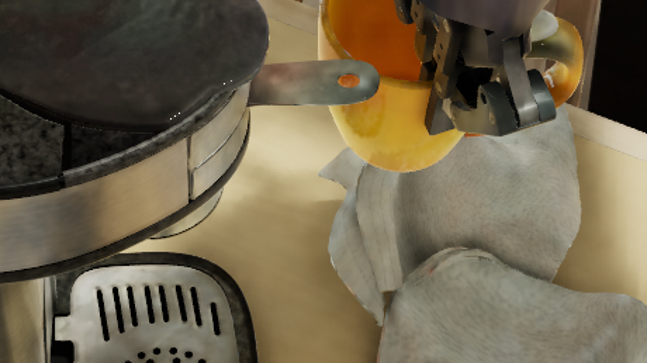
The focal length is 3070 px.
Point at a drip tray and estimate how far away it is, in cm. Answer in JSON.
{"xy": [135, 339], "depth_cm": 153.6}
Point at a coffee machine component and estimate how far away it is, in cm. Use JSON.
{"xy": [282, 86], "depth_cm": 130.8}
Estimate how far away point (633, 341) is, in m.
1.488
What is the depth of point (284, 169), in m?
1.622
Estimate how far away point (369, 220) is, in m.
1.520
